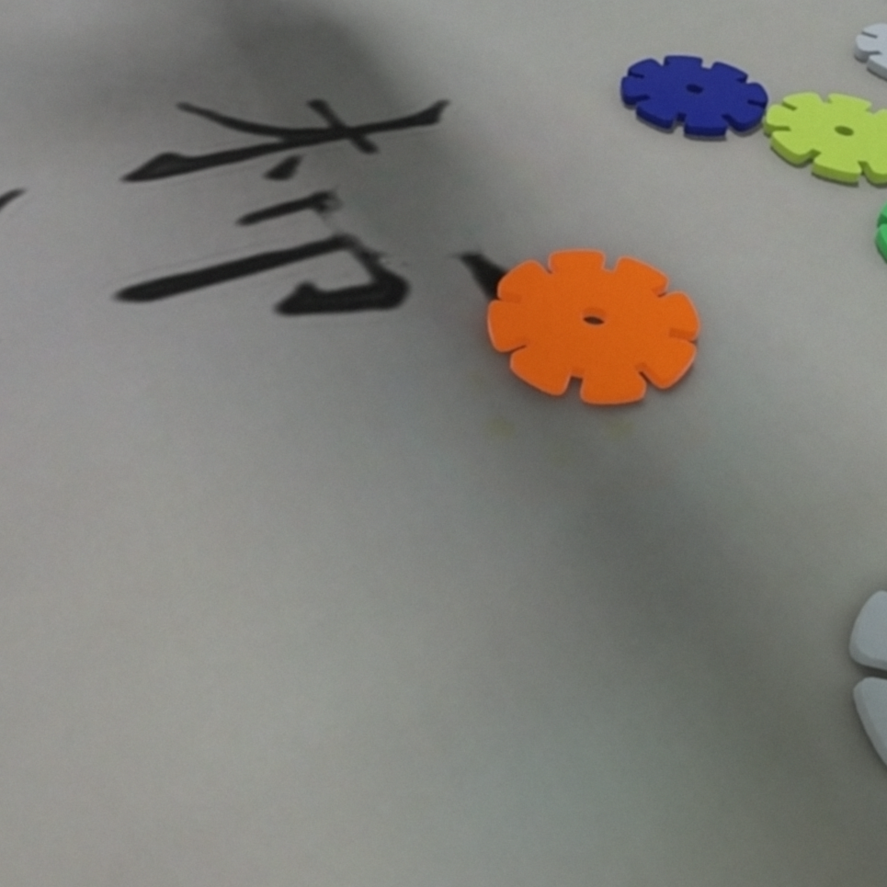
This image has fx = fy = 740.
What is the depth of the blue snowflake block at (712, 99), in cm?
16.1
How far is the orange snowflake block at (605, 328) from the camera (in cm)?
11.7
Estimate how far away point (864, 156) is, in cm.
15.2
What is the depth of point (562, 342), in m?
0.112
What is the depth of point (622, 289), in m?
0.121
